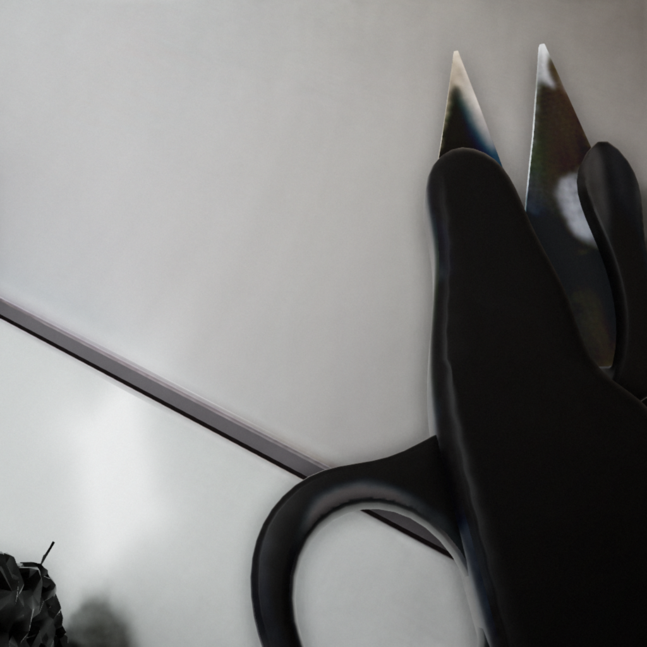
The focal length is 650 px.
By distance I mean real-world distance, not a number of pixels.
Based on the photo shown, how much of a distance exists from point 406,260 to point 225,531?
0.05 metres

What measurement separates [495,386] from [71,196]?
7.3 centimetres

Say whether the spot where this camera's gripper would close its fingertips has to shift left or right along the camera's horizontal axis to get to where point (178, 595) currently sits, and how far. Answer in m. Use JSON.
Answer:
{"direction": "left", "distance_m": 0.027}

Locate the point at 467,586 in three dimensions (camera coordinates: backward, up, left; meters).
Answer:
(-0.075, -0.031, -0.017)

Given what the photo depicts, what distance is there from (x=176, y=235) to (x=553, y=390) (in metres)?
0.06

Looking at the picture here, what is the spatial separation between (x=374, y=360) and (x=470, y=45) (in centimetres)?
6.3

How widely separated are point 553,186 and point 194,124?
6.0 cm

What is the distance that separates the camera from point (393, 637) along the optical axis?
7.9 centimetres

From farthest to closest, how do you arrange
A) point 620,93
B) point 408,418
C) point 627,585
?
point 620,93 → point 408,418 → point 627,585

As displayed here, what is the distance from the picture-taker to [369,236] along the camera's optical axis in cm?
10.1

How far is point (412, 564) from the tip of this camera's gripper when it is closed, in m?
0.008

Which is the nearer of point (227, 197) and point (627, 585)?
point (627, 585)

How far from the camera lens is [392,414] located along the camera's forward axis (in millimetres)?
90

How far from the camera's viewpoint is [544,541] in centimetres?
7.1

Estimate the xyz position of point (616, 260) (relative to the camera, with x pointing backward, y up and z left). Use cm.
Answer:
(-8.7, 0.8, -3.9)

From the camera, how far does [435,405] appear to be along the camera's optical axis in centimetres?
7.9

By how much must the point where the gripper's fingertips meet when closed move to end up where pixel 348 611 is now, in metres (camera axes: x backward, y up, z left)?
(-0.005, -0.002, 0.005)

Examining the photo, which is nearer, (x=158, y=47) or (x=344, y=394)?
(x=344, y=394)

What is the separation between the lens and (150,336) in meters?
0.10

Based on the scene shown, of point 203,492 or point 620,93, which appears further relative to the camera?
point 620,93

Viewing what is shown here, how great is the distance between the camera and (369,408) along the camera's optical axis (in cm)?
9.0

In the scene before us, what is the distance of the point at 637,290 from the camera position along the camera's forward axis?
0.278 ft

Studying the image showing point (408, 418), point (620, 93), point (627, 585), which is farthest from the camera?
point (620, 93)

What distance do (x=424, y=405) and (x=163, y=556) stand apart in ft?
0.13

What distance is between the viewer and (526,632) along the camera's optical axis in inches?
2.66

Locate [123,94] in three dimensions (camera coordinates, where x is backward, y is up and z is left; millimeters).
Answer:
(-113, 40, 35)
